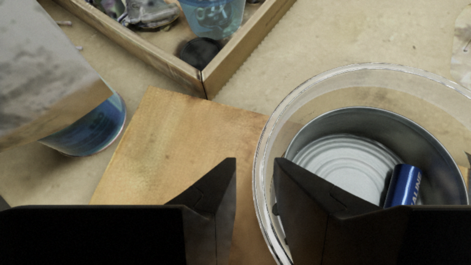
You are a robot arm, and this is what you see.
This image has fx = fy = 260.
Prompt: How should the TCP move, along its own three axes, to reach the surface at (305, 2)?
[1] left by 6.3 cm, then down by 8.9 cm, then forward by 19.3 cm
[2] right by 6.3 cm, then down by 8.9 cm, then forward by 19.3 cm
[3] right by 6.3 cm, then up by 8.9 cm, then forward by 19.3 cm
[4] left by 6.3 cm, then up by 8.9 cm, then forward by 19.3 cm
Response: [3]

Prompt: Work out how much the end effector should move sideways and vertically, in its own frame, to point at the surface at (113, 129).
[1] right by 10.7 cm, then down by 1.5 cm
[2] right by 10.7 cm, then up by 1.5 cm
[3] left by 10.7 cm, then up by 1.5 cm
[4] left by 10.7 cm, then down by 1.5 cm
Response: [4]

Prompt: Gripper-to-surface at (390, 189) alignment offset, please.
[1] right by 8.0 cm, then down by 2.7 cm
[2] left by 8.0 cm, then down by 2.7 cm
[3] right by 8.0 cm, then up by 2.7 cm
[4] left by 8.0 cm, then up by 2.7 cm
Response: [1]

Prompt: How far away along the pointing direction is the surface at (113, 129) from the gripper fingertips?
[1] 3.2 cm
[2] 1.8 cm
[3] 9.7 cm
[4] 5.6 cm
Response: [3]

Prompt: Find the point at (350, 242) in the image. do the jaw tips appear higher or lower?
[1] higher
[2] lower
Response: [1]

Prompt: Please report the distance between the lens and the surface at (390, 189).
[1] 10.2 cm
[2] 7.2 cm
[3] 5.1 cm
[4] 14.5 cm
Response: [4]

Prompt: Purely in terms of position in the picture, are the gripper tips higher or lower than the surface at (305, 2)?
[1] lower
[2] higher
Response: [1]

